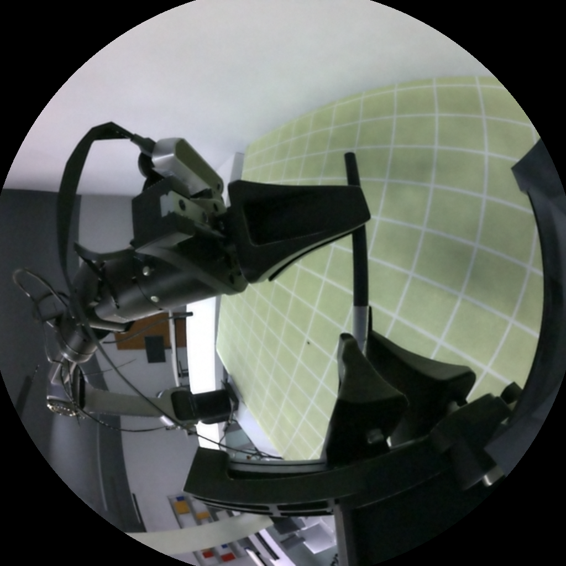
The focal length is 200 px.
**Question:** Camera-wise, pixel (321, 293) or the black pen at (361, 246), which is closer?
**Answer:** the black pen at (361, 246)

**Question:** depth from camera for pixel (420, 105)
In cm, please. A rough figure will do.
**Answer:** ~11 centimeters

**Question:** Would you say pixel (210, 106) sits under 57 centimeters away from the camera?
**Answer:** yes

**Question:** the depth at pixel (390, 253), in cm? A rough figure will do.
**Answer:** ~16 centimeters

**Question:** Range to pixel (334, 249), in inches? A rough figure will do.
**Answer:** ~9 inches

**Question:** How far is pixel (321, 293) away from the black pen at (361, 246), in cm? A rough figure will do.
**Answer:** ~13 centimeters

